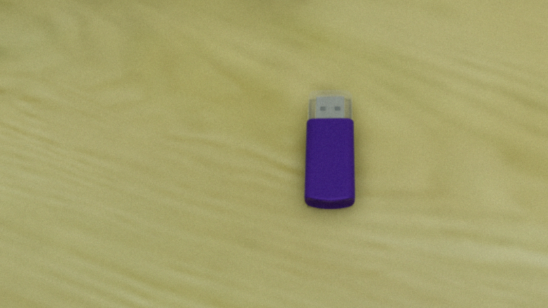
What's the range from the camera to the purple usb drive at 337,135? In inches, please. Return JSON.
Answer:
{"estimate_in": 9.1}
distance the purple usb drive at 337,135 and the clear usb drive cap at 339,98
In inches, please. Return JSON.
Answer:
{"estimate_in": 0.7}
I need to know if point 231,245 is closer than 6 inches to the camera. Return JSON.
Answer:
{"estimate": false}
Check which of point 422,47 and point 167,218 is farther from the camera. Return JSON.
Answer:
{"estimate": "point 422,47"}
